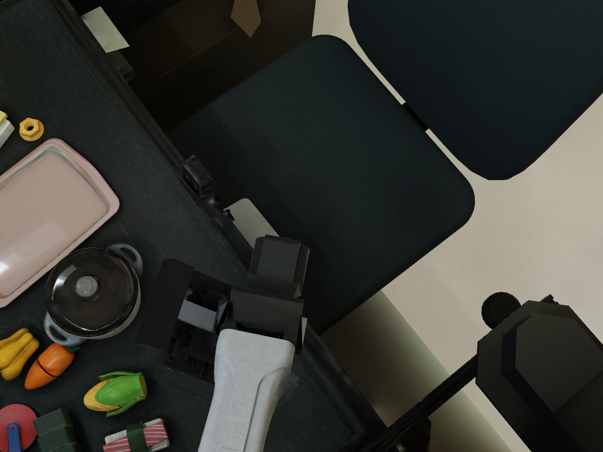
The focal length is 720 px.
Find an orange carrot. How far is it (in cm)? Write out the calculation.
Location: (59, 354)
Opposite edges: (50, 345), (70, 364)
Size in pixels = √((70 − 50)² + (364 − 345)²) = 28 px
True size ≈ 3.5 cm
Distance from the camera = focal length × true size ÷ size in pixels = 720 × 3.5 ÷ 28 = 90.0 cm
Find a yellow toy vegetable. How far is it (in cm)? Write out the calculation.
Location: (19, 349)
Opposite edges: (4, 346), (25, 362)
Size in pixels = √((25 − 4)² + (362 − 346)²) = 26 px
True size ≈ 3.3 cm
Distance from the camera = focal length × true size ÷ size in pixels = 720 × 3.3 ÷ 26 = 91.4 cm
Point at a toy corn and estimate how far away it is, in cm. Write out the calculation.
Location: (116, 392)
Opposite edges: (94, 398), (140, 385)
Size in pixels = √((140 − 94)² + (398 − 385)²) = 48 px
True size ≈ 5.6 cm
Distance from the camera = focal length × true size ÷ size in pixels = 720 × 5.6 ÷ 48 = 84.0 cm
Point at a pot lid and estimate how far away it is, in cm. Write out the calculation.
Location: (103, 295)
Opposite edges: (57, 325), (125, 258)
Size in pixels = √((125 − 57)² + (325 − 258)²) = 95 px
True size ≈ 11.5 cm
Distance from the camera = focal length × true size ÷ size in pixels = 720 × 11.5 ÷ 95 = 87.2 cm
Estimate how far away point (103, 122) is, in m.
1.040
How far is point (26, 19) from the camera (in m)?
1.084
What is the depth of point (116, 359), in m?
0.941
